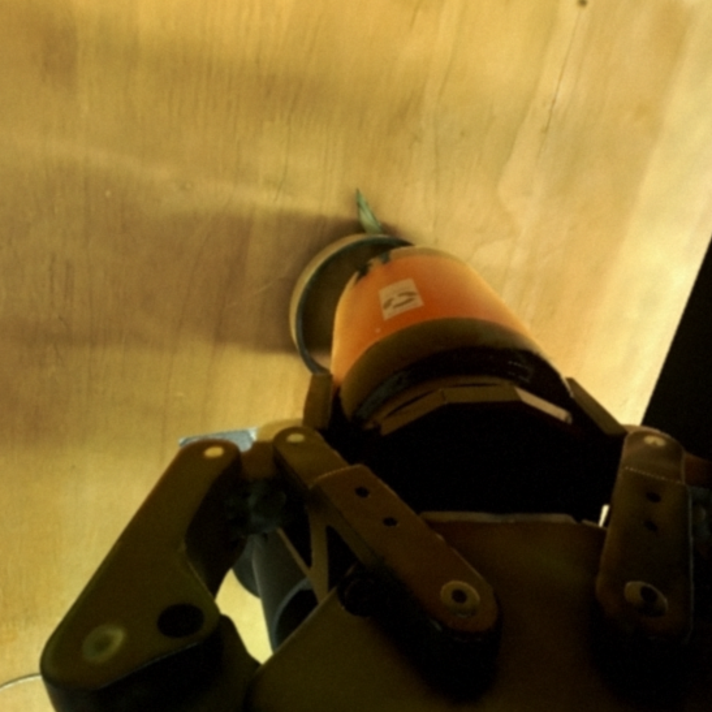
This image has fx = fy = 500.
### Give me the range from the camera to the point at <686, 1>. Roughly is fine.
27 cm

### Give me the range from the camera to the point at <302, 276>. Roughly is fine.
25 cm

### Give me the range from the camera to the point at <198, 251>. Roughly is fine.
24 cm

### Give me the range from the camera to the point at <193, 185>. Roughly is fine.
23 cm

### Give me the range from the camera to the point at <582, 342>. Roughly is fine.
33 cm

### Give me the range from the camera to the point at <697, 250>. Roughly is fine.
34 cm

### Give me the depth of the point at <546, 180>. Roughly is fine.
28 cm

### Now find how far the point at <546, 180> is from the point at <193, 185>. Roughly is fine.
19 cm

